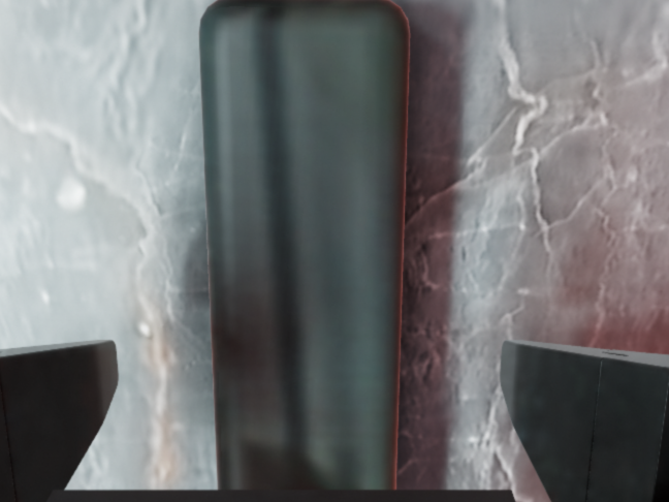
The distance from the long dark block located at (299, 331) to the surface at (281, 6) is 66mm.
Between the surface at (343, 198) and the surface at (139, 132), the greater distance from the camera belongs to the surface at (139, 132).
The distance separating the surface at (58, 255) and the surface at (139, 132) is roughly 37mm.
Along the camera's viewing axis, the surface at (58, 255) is 202mm out.
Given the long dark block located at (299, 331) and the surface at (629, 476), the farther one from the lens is the long dark block located at (299, 331).
